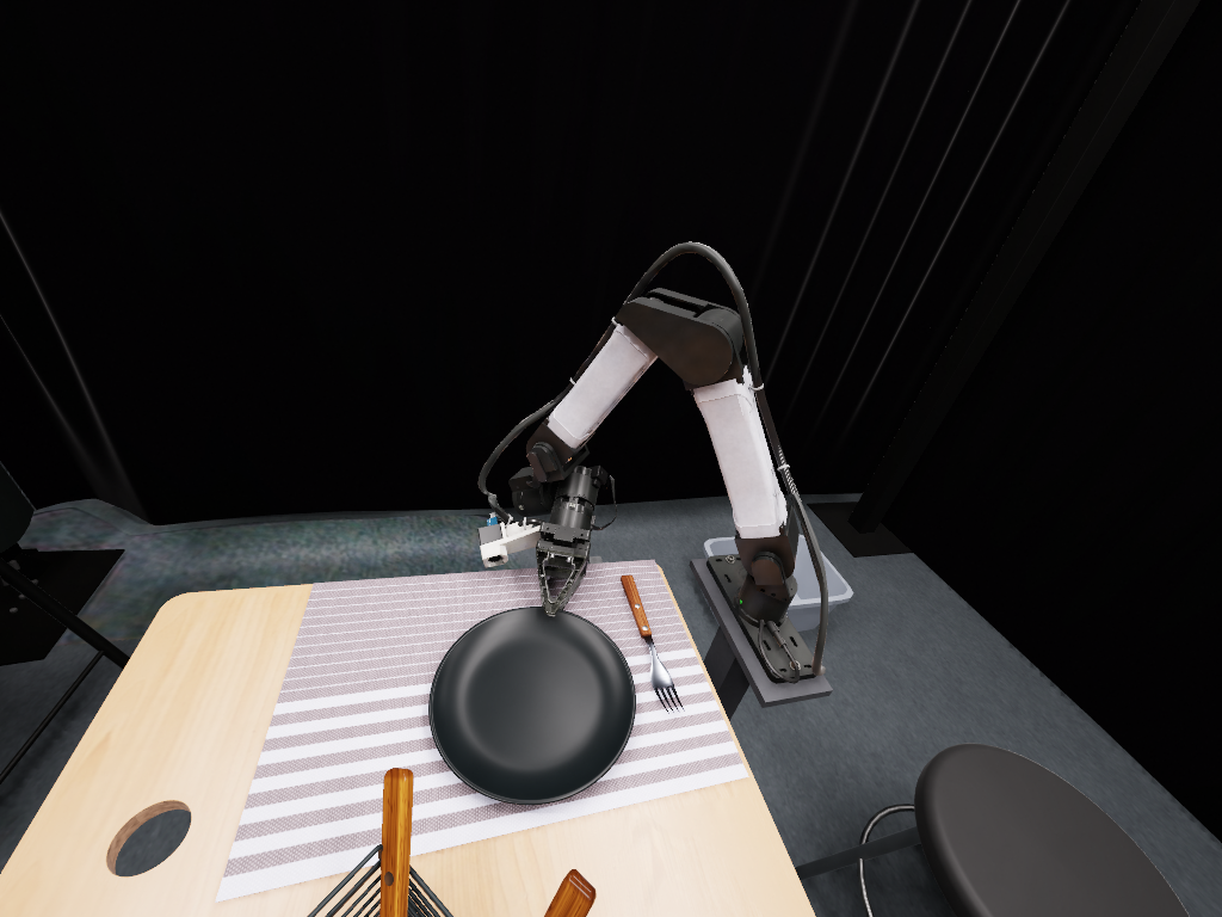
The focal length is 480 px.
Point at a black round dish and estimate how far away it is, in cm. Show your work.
Position in the image: (510, 734)
Opposite edges: (428, 706), (636, 706)
Size in pixels = 636 - 428 = 208 px
Physical size ≈ 20.9 cm
Depth = focal length × physical size / size in pixels = 480 × 20.9 / 208 = 48.2 cm
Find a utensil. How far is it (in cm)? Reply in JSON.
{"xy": [400, 884], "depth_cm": 27.9}
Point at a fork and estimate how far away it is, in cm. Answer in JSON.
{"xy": [628, 585], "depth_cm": 65.9}
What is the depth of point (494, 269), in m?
1.124
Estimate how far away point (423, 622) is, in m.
0.571
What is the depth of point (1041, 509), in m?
1.501
